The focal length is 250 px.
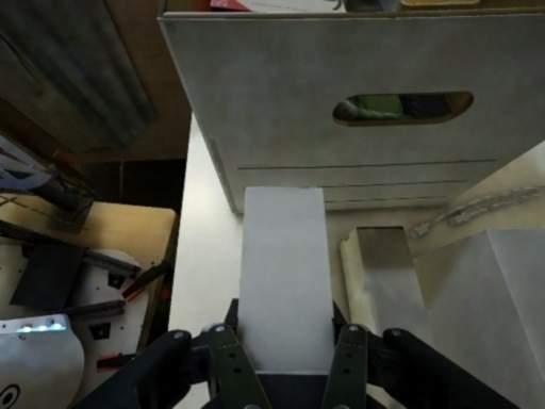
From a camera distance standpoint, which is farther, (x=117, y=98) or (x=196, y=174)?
(x=117, y=98)

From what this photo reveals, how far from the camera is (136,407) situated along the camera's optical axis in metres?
0.076

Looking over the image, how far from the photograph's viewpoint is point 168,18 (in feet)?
0.427

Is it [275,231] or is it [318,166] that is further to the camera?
[318,166]

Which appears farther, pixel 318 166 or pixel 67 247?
pixel 67 247

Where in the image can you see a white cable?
(460, 217)

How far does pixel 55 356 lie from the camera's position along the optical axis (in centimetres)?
39.1

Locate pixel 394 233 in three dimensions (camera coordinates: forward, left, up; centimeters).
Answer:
(27.4, -13.2, -3.2)

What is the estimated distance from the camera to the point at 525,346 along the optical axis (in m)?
0.184

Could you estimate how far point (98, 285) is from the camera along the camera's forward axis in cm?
50.2

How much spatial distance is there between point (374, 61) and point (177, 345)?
18.5cm

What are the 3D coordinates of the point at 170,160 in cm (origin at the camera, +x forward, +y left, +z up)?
(150.8, 60.8, 26.4)

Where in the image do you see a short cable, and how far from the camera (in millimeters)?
(414,233), 331 millimeters

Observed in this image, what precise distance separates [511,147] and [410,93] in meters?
0.149

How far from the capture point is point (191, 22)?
5.17 inches

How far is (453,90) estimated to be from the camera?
17.5cm

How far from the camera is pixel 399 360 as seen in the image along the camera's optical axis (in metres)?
0.112

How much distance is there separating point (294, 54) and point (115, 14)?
73.4cm

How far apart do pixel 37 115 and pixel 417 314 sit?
1.264 meters
